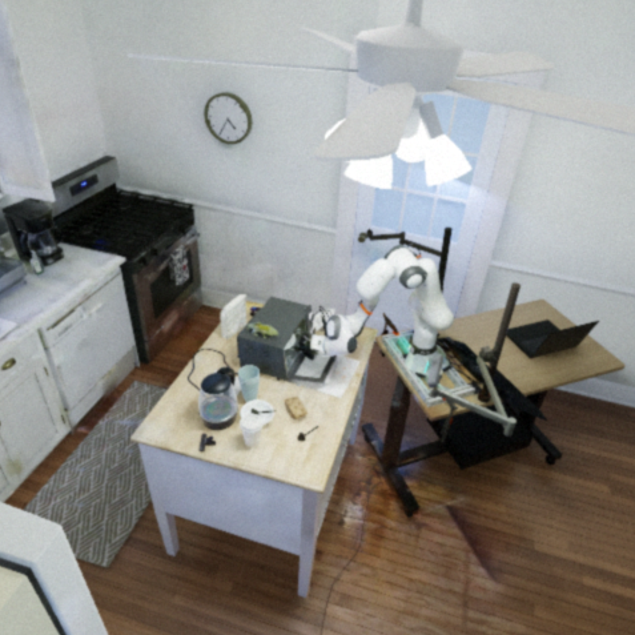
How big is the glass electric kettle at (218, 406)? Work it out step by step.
True span ≈ 23.6 cm
Edges: (218, 370), (218, 428)
Span in the image = 428 − 370 = 58 px
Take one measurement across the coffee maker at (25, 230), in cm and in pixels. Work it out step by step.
True span ≈ 25.3 cm
Edges: (10, 236), (53, 221)
Span in the image = √((53 − 10)² + (236 − 221)²) = 46 px
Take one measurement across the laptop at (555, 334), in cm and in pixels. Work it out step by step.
True span ≈ 41.1 cm
Edges: (515, 344), (594, 326)
Span in the image = √((594 − 515)² + (344 − 326)²) = 81 px
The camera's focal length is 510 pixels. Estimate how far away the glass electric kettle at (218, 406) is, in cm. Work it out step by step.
Depth = focal length × true span / span in the image = 510 × 23.6 / 58 = 207.5 cm
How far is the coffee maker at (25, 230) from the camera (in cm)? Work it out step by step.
Depth = focal length × true span / span in the image = 510 × 25.3 / 46 = 280.5 cm
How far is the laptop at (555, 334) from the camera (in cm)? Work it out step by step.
Depth = focal length × true span / span in the image = 510 × 41.1 / 81 = 258.8 cm
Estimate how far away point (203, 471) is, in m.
2.05
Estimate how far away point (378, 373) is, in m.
3.74
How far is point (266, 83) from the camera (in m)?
3.12
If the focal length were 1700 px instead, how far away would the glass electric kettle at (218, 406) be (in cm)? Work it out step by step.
Depth = focal length × true span / span in the image = 1700 × 23.6 / 58 = 691.7 cm
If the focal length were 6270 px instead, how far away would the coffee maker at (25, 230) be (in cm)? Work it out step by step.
Depth = focal length × true span / span in the image = 6270 × 25.3 / 46 = 3448.5 cm
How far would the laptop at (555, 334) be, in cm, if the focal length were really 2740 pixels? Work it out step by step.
Depth = focal length × true span / span in the image = 2740 × 41.1 / 81 = 1390.3 cm
